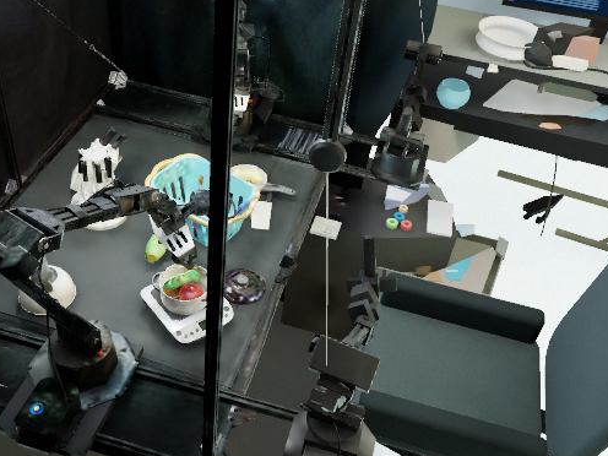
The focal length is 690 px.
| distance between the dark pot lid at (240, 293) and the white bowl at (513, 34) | 1.36 m |
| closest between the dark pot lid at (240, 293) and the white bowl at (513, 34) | The dark pot lid |
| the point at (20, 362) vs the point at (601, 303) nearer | The point at (20, 362) |
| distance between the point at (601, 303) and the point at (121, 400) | 1.13 m |
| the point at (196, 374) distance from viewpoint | 1.45 m |
